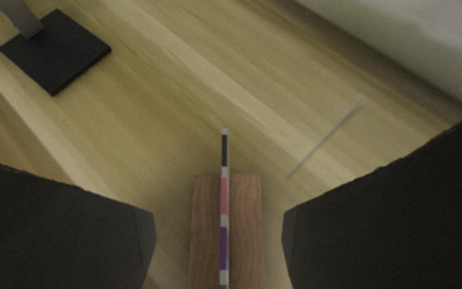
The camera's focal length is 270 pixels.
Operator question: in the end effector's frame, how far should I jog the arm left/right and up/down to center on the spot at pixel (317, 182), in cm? 7.7cm to the right, 6.6cm down.
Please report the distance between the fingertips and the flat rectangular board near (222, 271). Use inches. 2.1in.
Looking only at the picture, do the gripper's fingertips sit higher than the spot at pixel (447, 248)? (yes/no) Yes.
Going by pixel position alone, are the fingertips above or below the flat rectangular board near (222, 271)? Above.
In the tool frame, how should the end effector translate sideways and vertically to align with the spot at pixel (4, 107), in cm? 21.5cm to the left, 1.6cm down.
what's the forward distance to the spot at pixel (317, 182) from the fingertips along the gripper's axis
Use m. 0.129m.
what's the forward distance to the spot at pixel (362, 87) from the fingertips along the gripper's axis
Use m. 0.199m.
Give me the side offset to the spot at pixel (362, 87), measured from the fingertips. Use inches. 5.3in to the right.
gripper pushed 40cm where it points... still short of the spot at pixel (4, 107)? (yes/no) No.
